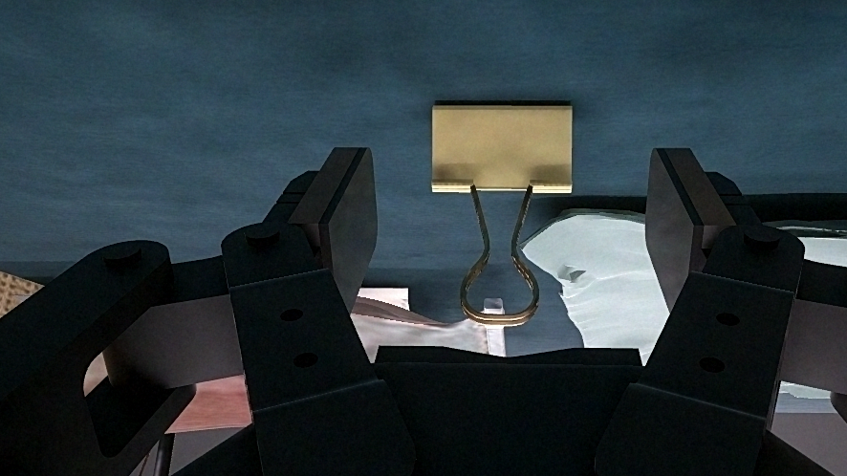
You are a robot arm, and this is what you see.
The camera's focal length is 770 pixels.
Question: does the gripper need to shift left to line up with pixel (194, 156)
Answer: Yes

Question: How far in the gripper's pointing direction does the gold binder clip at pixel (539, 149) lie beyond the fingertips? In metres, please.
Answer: Approx. 0.024 m

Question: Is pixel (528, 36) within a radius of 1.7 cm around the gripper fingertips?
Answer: No

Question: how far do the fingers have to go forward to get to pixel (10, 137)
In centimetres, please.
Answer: Approx. 4.6 cm

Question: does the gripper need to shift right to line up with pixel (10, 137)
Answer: No

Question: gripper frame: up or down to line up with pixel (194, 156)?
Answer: Down

